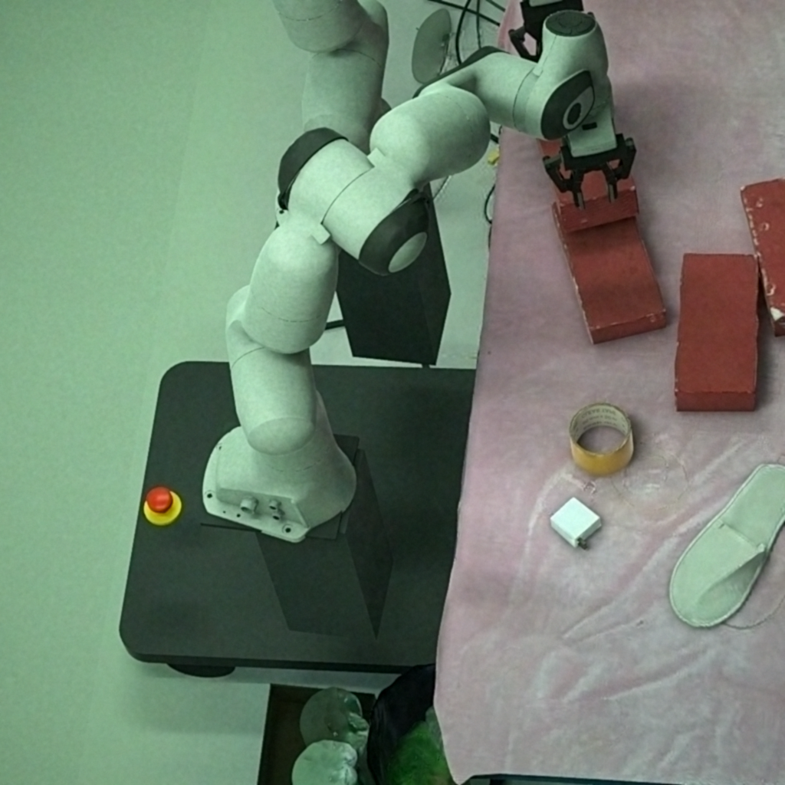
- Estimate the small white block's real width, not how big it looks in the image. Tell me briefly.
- It measures about 0.06m.
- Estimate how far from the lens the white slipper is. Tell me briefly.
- Somewhere near 4.02m.
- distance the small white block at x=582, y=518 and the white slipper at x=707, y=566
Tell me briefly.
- 0.19m or so.
